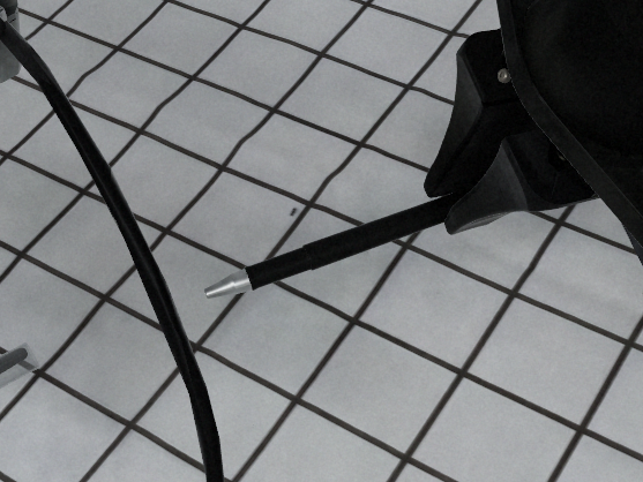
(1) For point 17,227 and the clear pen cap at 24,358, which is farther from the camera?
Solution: Point 17,227
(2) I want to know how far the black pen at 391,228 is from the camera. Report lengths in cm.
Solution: 39.5cm
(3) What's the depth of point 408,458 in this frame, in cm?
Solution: 39.8cm
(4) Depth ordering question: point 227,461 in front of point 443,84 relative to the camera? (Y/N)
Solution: Y
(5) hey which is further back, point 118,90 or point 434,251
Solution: Point 118,90
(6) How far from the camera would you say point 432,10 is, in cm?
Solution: 53.8cm
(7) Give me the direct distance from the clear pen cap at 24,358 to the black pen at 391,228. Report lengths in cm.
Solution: 13.0cm
